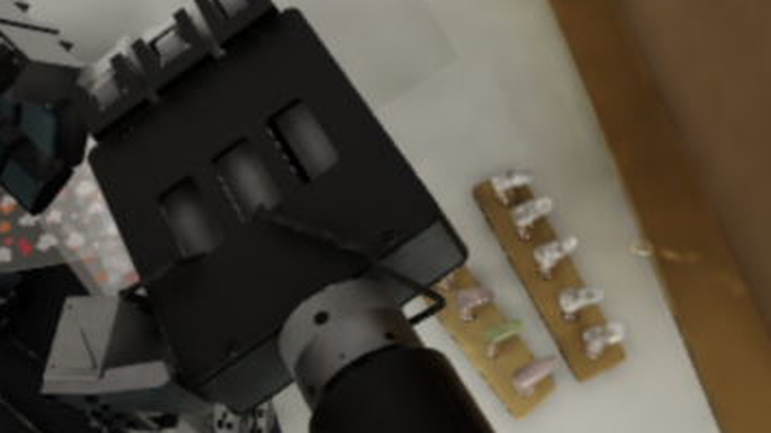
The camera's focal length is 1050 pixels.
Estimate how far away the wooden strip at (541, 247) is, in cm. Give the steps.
Physical size ~ 11.0 cm
Endpoints: (498, 170), (609, 368)
Size in pixels = sqrt((609 - 498)**2 + (368 - 170)**2) = 227 px
Distance = focal length * physical size / size in pixels = 1050 * 11.0 / 227 = 50.9 cm
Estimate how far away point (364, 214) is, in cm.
34.7
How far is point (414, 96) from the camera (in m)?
0.571
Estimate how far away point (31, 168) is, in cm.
54.2
